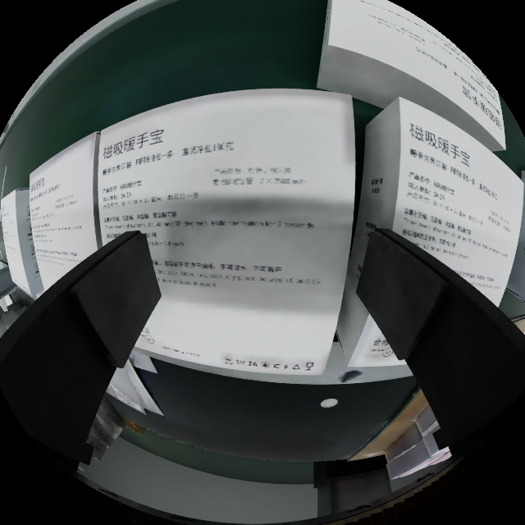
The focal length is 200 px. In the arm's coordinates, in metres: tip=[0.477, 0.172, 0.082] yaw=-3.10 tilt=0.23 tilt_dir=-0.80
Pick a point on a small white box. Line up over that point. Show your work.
Small white box: pixel (241, 242)
Spot straight below the gripper: (262, 258)
Gap right in the picture ≈ -0.008 m
Gap up in the picture ≈ 0.006 m
Picture right, in the arm's axes = (cos(yaw), sin(yaw)) = (cos(-3.10), sin(-3.10)) = (-0.999, -0.042)
Picture up, in the arm's axes = (-sin(yaw), cos(yaw)) = (0.042, -0.999)
Move = gap right × picture right + gap up × picture up = -0.008 × (-0.999, -0.042) + 0.006 × (0.042, -0.999) = (0.008, -0.006) m
Target = tip + move = (0.477, 0.172) + (0.008, -0.006) = (0.485, 0.166) m
Length of the move = √(0.008² + (-0.006)²) = 0.010 m
Lined up already (within 0.02 m)? 0.010 < 0.02, so yes
